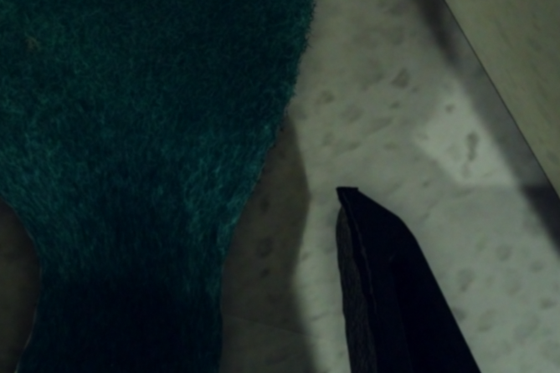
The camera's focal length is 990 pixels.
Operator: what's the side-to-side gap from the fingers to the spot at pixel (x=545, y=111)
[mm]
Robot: Taken left-right from the claw, the spot at pixel (x=545, y=111) is located 59 millimetres right.
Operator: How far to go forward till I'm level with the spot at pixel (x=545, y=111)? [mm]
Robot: Only counting the approach direction, the spot at pixel (x=545, y=111) is forward of the fingertip plane by 12 millimetres.
